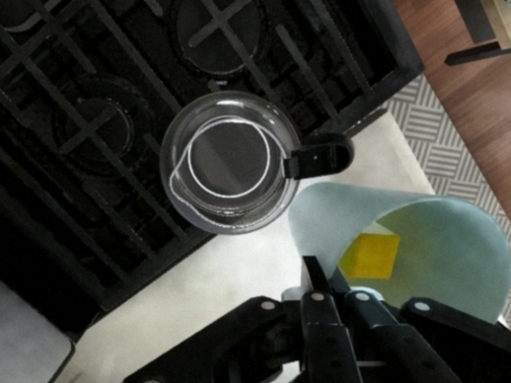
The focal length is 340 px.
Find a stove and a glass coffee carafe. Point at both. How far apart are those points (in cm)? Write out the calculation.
Stove: at (56, 249), depth ≈ 45.5 cm
Glass coffee carafe: at (248, 140), depth ≈ 43.0 cm
Gap in the image plane ≈ 29.1 cm
Depth gap = 45.5 - 43.0 = 2.5 cm
Straight-line distance = sqrt(gap in the image plane^2 + depth gap^2) = sqrt(29.1^2 + 2.5^2) = 29.2 cm
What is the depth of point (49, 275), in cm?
46.1
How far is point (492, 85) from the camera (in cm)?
138.0
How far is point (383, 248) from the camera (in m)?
0.19
